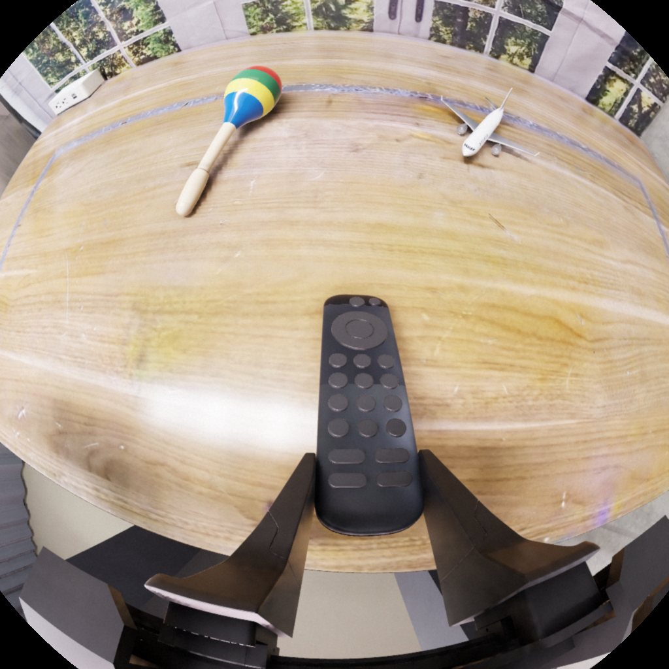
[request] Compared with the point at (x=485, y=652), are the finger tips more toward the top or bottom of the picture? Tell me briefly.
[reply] The finger tips are closer to the top edge than the point at (x=485, y=652).
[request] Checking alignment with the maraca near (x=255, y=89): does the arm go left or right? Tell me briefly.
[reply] From what I can see, left.
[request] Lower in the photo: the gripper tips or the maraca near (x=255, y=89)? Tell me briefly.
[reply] The gripper tips are lower in the photo.
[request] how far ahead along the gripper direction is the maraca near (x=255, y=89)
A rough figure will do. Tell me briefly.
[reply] Close to 0.20 m.
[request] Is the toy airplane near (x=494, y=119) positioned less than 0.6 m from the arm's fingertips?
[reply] Yes.
